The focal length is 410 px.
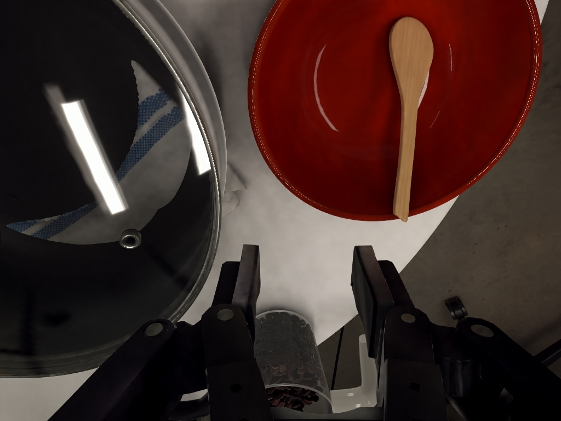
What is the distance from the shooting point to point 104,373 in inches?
3.87

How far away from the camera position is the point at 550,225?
46.83 inches

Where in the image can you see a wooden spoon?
(403, 34)

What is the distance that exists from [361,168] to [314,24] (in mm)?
99

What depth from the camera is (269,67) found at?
0.23m

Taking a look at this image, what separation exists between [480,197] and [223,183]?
106.4 centimetres

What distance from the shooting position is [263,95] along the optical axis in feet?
0.77

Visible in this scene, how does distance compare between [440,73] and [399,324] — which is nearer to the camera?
[399,324]

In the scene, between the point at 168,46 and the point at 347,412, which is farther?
the point at 168,46

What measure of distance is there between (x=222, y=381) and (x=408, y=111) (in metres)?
0.22

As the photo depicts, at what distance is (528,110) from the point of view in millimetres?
236

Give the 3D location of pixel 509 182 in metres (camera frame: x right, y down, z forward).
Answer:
(0.618, -0.075, 1.115)

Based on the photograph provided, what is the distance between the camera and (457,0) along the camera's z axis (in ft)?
0.78

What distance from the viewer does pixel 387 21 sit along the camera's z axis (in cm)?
25.8

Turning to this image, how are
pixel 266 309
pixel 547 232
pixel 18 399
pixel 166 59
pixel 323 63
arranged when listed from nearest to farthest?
1. pixel 166 59
2. pixel 323 63
3. pixel 266 309
4. pixel 18 399
5. pixel 547 232

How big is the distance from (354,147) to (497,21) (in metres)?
0.11

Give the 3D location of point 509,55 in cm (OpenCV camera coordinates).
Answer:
(13.0, -8.8, 23.5)

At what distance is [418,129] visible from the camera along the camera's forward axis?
0.29 m
